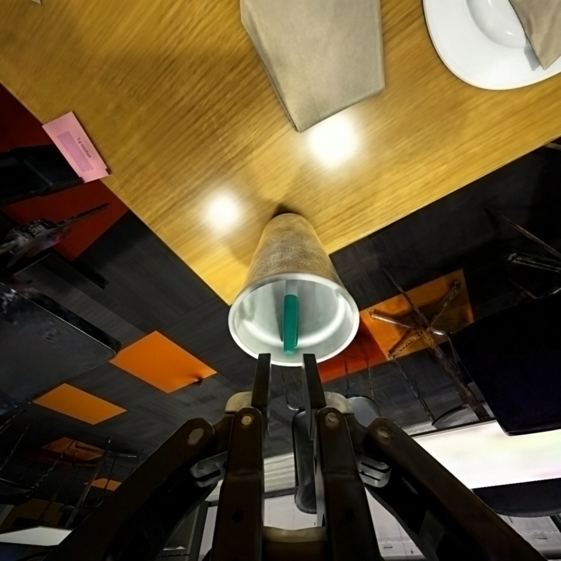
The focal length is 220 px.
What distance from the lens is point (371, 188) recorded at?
9.36 inches

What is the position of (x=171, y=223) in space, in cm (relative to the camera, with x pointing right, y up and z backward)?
(-13.0, 6.8, -26.3)

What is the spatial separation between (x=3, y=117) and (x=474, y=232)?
81.05 inches

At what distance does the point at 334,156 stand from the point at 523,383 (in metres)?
0.846

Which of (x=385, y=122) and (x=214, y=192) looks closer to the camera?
(x=385, y=122)

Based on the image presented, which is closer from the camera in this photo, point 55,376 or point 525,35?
point 525,35

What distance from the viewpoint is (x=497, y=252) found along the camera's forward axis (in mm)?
1158

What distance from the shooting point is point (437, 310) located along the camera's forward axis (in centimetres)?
131.5

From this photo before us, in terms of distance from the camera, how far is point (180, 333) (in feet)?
5.042

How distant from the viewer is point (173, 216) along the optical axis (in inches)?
10.13

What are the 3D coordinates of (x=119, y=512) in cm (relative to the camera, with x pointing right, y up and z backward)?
(-4.4, -6.4, -6.1)

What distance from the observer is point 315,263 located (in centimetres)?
14.8

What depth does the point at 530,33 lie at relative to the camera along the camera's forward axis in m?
0.162

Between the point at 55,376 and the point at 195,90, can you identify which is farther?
the point at 55,376

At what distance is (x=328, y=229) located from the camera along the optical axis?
0.265m

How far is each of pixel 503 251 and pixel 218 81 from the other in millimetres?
1561

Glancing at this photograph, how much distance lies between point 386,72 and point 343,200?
106 millimetres
